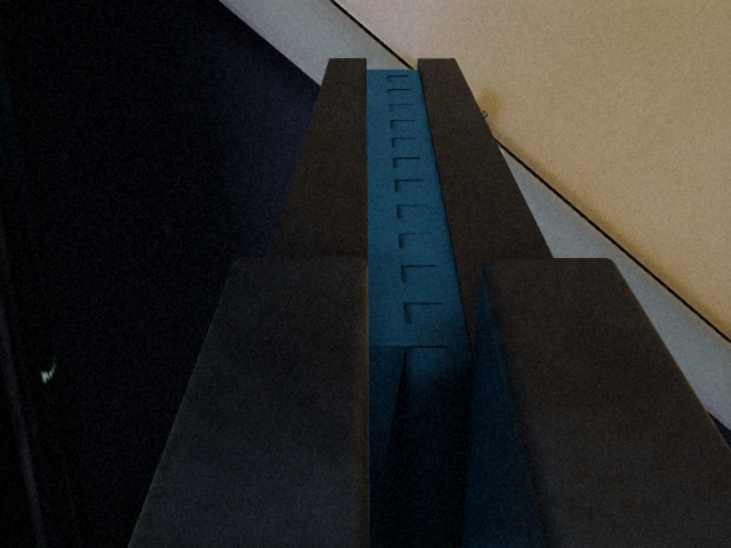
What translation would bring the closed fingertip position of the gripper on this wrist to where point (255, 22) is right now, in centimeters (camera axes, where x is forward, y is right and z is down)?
(16.7, -3.5, -6.0)

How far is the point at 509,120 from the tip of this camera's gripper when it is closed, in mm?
177

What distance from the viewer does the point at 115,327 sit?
11.79 inches

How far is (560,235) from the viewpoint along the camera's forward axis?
0.866 ft

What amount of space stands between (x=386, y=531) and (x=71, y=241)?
0.267 m

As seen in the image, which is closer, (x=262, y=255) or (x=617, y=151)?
(x=617, y=151)

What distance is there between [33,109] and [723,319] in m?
0.226

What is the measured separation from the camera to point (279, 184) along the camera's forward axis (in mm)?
281

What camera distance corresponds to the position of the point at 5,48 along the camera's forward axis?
27.6 centimetres

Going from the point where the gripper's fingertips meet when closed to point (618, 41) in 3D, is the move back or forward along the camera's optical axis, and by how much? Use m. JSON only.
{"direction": "forward", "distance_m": 0.160}

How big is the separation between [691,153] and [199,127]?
0.492 ft

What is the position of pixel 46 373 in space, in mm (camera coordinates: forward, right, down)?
(299, -109, 34)

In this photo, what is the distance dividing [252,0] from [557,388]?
0.241m

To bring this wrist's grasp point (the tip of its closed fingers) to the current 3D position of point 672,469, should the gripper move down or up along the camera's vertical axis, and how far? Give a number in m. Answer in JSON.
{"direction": "down", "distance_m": 0.019}

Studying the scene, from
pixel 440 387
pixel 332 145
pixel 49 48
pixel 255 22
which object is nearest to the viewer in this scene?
pixel 440 387

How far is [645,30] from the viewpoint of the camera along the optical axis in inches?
9.68

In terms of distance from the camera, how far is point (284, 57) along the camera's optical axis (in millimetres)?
270

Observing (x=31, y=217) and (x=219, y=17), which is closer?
(x=219, y=17)

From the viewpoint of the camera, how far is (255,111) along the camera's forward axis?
0.902 feet

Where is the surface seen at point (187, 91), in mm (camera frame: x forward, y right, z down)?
(275, -56, -57)

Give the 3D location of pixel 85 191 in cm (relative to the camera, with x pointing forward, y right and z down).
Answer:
(28.7, -9.2, -2.7)

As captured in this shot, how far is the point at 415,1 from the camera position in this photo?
0.818 feet

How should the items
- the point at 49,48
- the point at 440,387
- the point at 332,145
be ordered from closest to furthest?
the point at 440,387, the point at 332,145, the point at 49,48

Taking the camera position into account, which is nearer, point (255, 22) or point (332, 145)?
point (332, 145)

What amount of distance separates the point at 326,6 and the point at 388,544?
226 mm

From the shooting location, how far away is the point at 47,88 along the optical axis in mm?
278
